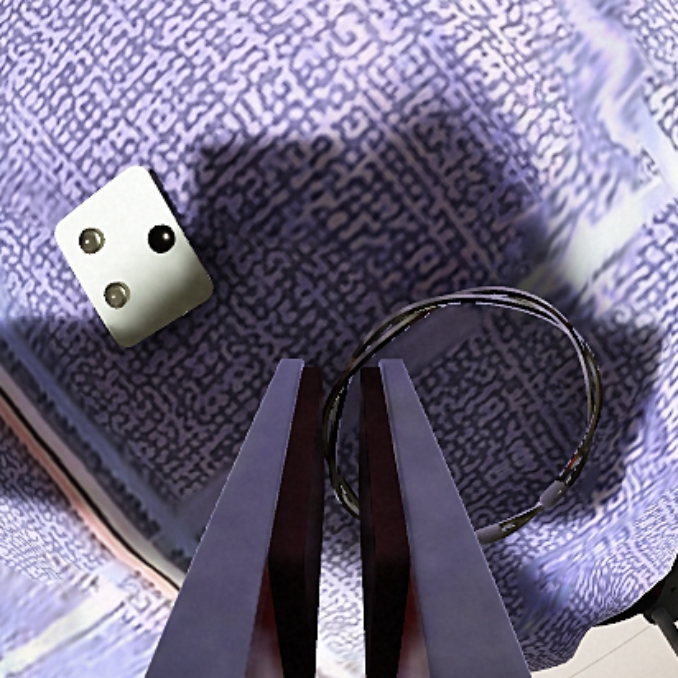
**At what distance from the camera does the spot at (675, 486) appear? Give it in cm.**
11.3 centimetres

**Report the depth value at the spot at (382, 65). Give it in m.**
0.087 metres

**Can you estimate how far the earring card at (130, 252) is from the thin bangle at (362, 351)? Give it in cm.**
5.1 centimetres

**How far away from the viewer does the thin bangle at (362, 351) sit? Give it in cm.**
7.4 centimetres

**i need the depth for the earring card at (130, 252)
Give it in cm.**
9.2 centimetres

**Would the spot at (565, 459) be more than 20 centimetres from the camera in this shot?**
no

